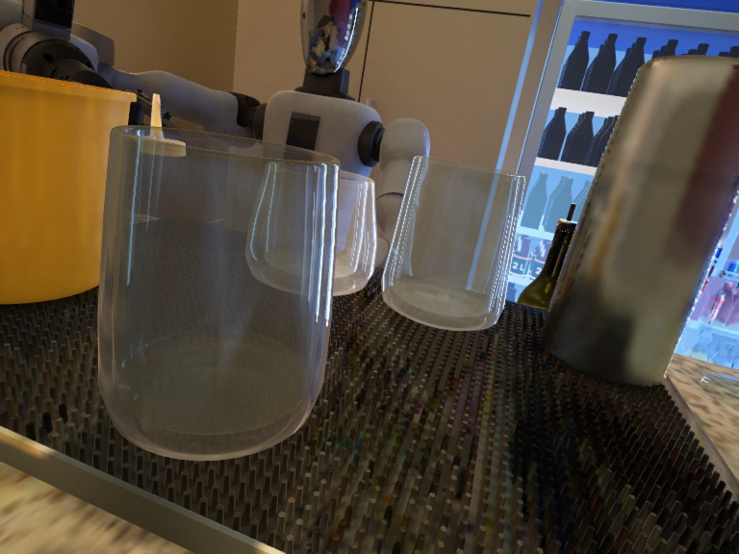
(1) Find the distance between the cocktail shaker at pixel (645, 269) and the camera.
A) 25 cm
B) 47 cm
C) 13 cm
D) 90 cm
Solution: A
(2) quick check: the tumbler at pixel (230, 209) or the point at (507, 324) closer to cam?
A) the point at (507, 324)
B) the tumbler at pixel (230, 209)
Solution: B
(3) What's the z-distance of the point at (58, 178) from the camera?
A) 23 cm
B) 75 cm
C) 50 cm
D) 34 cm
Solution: A
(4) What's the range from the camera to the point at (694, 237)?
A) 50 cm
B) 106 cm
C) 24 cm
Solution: C
